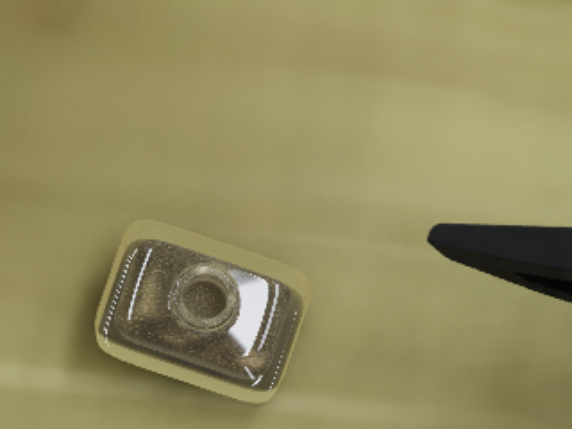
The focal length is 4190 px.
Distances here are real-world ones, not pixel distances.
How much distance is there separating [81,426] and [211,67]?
0.070 meters

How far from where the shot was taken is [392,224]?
0.771 metres

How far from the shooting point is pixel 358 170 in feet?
2.531

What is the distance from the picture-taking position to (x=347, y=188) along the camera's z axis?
77.1cm

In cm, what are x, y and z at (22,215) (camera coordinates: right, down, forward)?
(-4.8, 0.0, 76.8)

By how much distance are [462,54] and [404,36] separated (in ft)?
0.036

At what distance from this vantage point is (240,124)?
772mm

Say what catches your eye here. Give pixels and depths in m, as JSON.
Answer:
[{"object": "glittery nail polish bottle", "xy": [211, 336], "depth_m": 0.731}]

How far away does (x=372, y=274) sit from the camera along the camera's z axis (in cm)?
76.9

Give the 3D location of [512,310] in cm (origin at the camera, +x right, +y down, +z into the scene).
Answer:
(4.1, 1.8, 77.0)

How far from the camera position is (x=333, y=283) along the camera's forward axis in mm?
769

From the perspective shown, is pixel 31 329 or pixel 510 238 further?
pixel 31 329

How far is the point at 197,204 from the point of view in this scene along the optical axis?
2.525 ft

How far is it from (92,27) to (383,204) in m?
0.063

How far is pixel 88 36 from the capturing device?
0.772 metres
